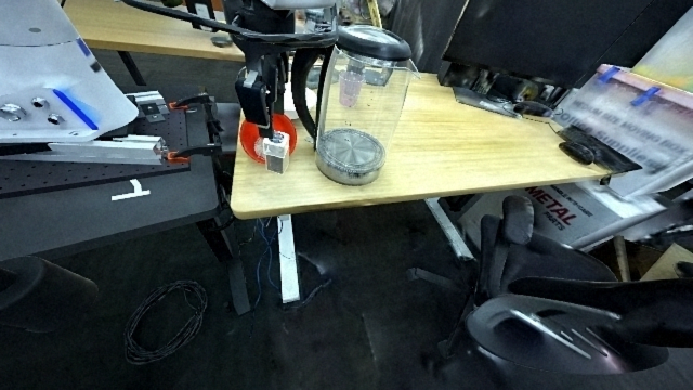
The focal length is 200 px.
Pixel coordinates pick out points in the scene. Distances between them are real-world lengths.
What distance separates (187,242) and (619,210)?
1901 millimetres

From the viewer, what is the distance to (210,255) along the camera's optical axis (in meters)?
1.046

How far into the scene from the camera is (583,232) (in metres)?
0.849

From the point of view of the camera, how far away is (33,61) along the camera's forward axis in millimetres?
319

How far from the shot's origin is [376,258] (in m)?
1.186

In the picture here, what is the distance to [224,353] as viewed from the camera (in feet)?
2.668

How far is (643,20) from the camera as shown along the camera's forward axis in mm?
1002

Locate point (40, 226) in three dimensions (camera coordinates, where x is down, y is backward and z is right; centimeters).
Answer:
(5.2, -33.0, -49.5)

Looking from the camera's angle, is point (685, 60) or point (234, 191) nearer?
point (234, 191)

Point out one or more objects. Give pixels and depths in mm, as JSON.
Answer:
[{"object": "clear glass kettle", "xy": [362, 129], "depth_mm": 333}, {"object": "black computer mouse", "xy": [587, 156], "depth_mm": 652}, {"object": "office chair", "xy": [617, 332], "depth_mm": 450}, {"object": "black slab", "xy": [613, 165], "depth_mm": 655}, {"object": "black monitor", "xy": [497, 35], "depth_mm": 702}]

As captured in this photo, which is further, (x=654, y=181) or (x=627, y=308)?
(x=654, y=181)

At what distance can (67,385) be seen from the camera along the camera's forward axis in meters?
0.696

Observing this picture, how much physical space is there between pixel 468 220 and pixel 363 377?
109.8 cm

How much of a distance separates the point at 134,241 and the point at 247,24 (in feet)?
4.389

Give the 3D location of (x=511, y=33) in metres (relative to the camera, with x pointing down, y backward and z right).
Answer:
(-0.552, -0.694, 0.563)

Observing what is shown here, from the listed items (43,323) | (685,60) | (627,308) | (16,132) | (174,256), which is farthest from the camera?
(174,256)

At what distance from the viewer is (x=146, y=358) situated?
0.757 m

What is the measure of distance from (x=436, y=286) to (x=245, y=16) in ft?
4.294
